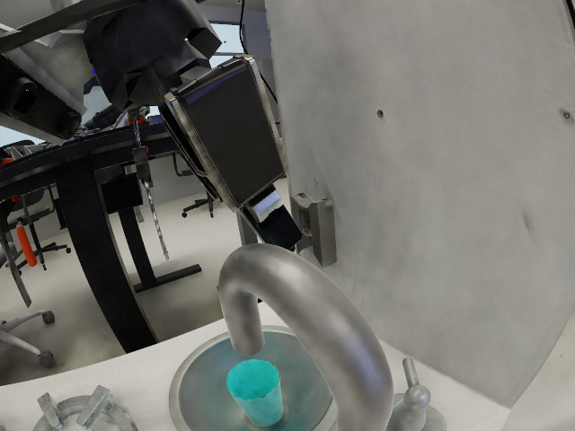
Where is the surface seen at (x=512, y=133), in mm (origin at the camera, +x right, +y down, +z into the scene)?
(121, -44, 96)

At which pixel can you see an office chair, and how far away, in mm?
[48, 358], 584 mm

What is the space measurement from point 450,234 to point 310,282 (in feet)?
0.43

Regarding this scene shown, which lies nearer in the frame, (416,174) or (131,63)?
(131,63)

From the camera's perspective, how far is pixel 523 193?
9.9cm

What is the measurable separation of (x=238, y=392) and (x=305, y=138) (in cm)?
26.3

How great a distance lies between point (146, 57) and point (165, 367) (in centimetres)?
27.0

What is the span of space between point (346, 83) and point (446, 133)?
0.09m

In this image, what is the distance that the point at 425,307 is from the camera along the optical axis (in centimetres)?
17.7

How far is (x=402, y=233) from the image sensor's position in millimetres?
183

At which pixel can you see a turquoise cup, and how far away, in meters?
(248, 380), 0.220 meters

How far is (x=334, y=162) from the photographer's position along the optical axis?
22.5 centimetres

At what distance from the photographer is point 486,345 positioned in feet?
0.43

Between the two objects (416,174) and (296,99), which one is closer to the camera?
(416,174)

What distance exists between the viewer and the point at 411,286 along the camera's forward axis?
7.34 inches

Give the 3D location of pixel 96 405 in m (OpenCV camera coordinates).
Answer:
(-0.164, 0.163, 0.133)

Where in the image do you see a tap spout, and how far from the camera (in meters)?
(312, 312), 0.063 meters

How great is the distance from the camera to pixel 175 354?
235 millimetres

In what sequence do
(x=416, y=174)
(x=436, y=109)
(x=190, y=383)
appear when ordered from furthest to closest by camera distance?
(x=190, y=383) → (x=416, y=174) → (x=436, y=109)

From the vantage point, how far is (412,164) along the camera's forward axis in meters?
0.16
